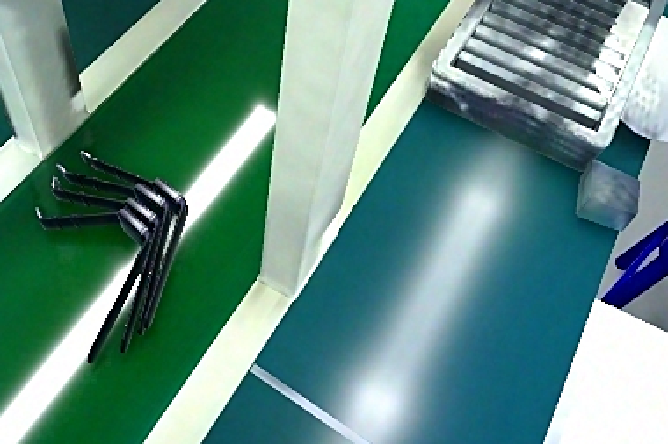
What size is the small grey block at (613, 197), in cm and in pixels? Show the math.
True size ≈ 6.2 cm
Edges: (578, 185), (637, 206)
Size in the image = sqrt((637 - 578)^2 + (206 - 185)^2) = 63 px
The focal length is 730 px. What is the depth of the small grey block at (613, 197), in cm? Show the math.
Depth = focal length * true size / size in the image = 730 * 6.2 / 63 = 71.8 cm
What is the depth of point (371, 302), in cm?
69.6
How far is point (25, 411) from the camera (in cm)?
61.3
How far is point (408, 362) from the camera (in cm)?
66.4
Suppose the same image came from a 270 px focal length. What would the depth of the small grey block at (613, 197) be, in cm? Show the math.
Depth = focal length * true size / size in the image = 270 * 6.2 / 63 = 26.6 cm
